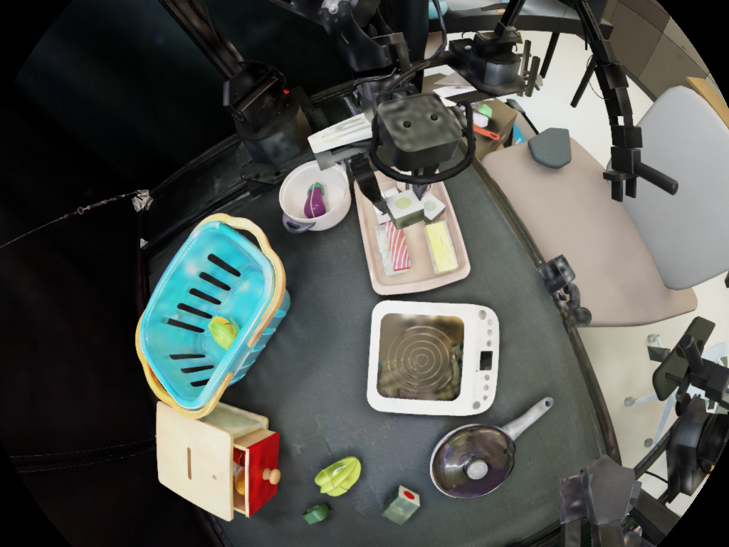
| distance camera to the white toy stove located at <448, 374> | 336 mm |
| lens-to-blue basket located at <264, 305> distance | 298 mm |
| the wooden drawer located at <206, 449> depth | 274 mm |
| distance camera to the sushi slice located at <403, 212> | 309 mm |
